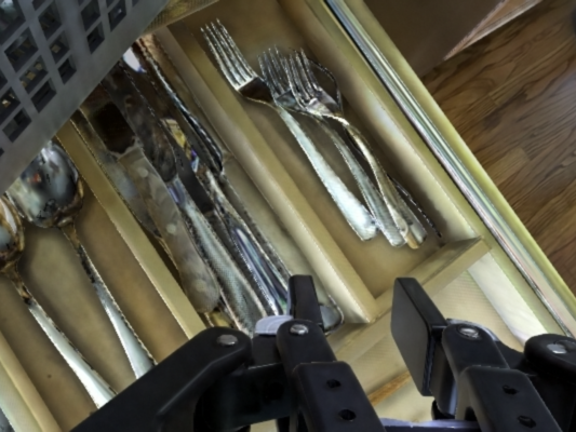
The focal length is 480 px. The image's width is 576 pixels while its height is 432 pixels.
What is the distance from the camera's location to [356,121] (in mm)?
355

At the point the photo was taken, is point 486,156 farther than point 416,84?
Yes

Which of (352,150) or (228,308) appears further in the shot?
(352,150)

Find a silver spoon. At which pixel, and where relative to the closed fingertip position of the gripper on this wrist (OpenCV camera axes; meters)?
[62, 191], offset (-0.160, -0.044, 0.120)

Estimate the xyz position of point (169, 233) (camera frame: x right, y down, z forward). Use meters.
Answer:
(-0.071, 0.011, 0.285)

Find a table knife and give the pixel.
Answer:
(266,216)

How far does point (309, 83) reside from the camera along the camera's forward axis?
35.2cm

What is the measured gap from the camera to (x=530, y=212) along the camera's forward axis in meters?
1.35

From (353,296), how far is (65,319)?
171mm

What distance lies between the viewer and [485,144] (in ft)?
4.50

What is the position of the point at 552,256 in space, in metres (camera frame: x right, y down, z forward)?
(0.719, 0.110, 1.337)

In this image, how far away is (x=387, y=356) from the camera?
1.050ft

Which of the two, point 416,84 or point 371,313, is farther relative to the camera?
point 416,84

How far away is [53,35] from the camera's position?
5.76 inches

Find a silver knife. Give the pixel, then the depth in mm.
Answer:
(168, 216), 287 mm

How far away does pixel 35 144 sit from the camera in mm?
178

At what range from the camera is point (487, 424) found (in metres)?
0.09

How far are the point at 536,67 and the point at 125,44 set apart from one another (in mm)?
1566

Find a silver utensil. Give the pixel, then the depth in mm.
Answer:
(263, 277), 300 mm

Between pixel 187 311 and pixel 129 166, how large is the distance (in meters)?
0.10

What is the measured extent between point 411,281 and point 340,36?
23.0 centimetres
